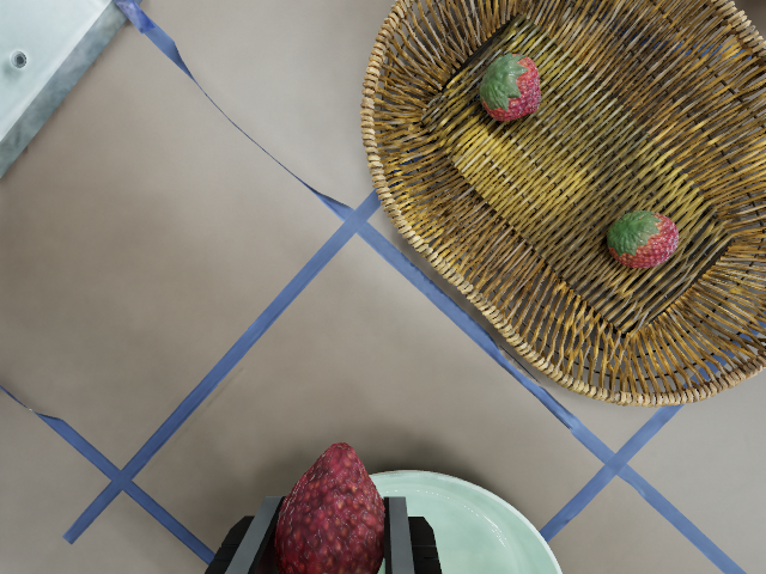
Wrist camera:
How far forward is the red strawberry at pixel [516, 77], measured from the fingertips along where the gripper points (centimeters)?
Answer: 9.1 centimeters
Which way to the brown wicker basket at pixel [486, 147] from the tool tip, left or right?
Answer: right
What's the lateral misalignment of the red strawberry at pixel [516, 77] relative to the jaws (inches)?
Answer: right: 3.3 inches
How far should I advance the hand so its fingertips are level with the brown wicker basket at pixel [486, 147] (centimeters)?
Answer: 12.3 centimeters
